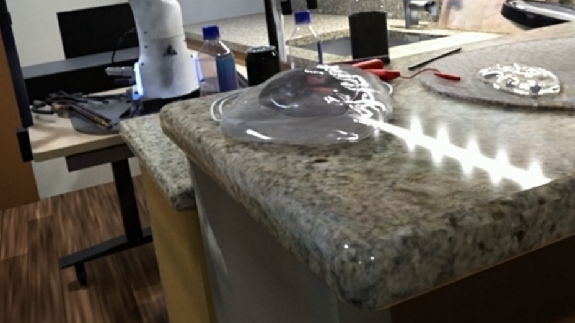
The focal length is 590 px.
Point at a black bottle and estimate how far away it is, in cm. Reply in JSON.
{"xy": [370, 38], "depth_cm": 108.7}
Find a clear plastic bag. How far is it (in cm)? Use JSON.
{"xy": [302, 101], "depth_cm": 57.2}
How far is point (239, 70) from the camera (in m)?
1.889
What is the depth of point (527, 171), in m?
0.404
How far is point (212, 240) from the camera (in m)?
0.730
